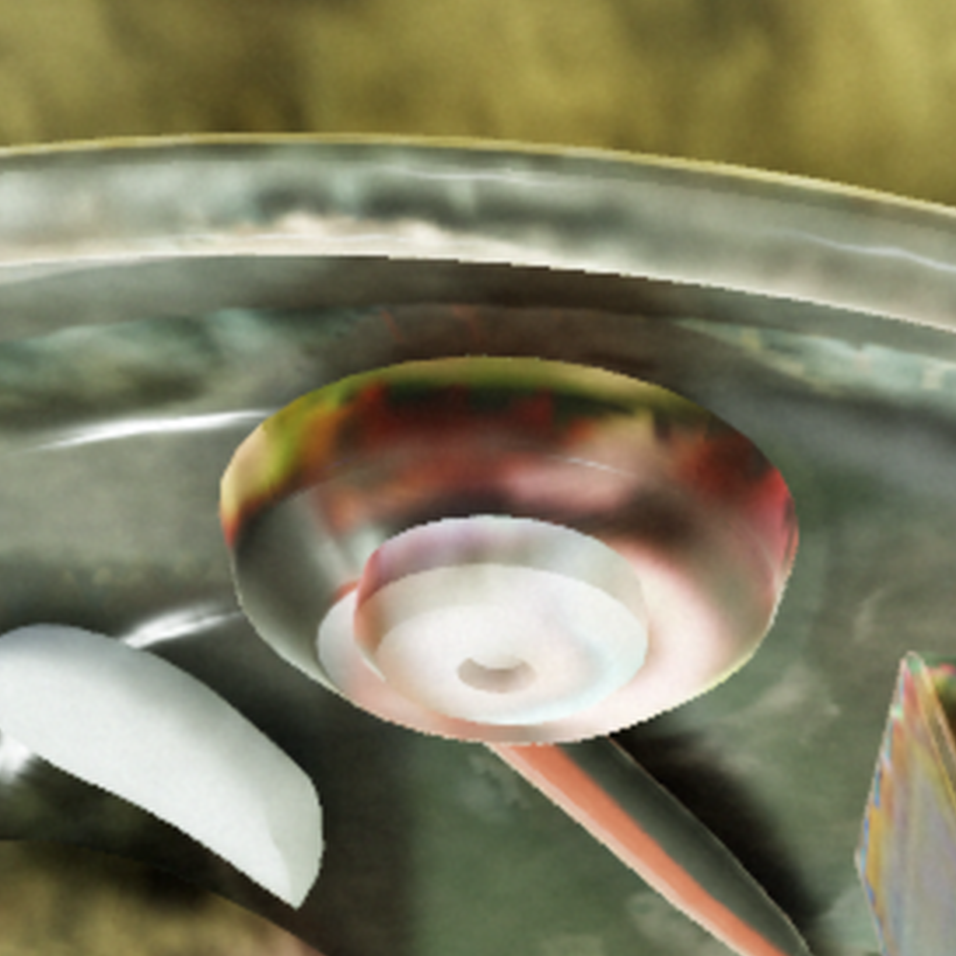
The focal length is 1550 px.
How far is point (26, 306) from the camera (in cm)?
12.1
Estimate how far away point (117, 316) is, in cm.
12.3
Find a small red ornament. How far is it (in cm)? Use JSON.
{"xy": [502, 614], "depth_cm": 10.9}
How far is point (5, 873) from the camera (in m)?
0.183
